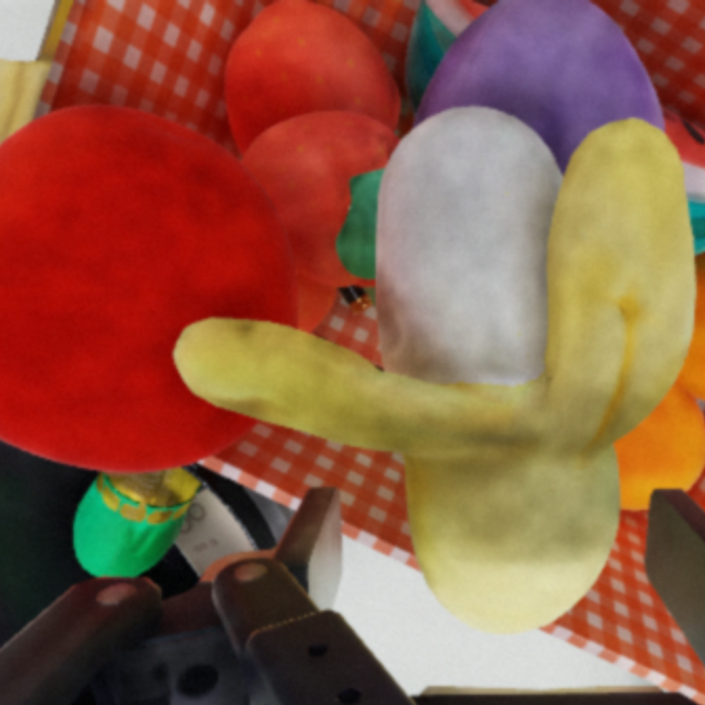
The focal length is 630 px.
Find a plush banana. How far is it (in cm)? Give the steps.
Position in the image: (494, 441)
Edge pixels: (394, 450), (665, 134)
Size in pixels = √((665 - 394)² + (450 - 134)²) = 416 px
Physical size ≈ 6.7 cm
Depth = focal length × physical size / size in pixels = 630 × 6.7 / 416 = 10.1 cm
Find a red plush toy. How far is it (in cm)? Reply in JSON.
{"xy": [28, 349], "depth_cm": 11.6}
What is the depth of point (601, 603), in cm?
20.2
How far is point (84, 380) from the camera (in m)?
0.119
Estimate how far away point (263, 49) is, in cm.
17.8
